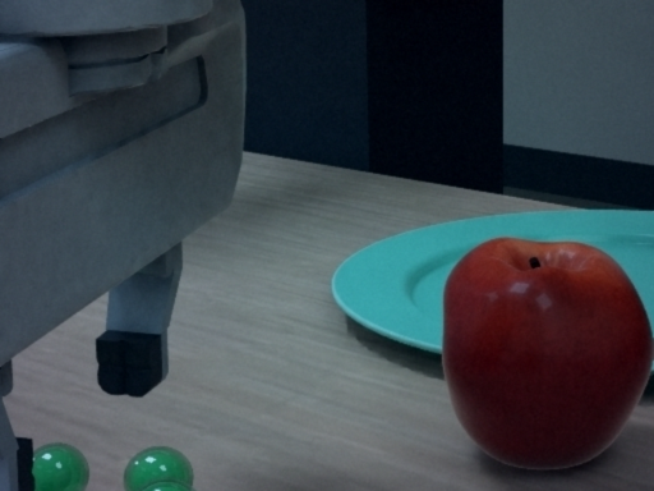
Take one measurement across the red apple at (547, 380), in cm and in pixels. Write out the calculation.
Real span ~ 7.7 cm
Edges: (547, 241), (547, 469)
Span in pixels = 469 - 241 = 228 px
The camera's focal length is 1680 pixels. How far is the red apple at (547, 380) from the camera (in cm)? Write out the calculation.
Depth = focal length * real span / span in pixels = 1680 * 7.7 / 228 = 56.7 cm
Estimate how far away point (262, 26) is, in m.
1.15
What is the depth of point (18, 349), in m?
0.40
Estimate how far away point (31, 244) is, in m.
0.40
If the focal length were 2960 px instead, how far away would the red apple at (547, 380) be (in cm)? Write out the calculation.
Depth = focal length * real span / span in pixels = 2960 * 7.7 / 228 = 100.0 cm
